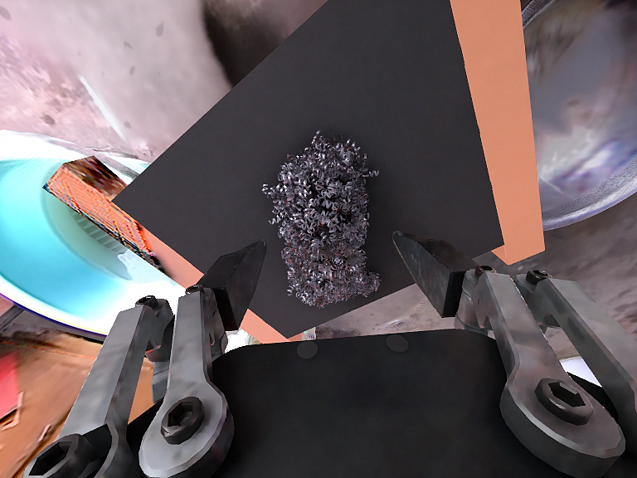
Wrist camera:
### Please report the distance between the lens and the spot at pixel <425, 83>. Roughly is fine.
Estimated at 11 cm.

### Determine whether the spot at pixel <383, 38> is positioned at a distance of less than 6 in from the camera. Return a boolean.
true

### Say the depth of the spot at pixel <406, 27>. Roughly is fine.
Somewhere near 10 cm.

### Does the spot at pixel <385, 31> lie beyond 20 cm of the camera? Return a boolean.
false

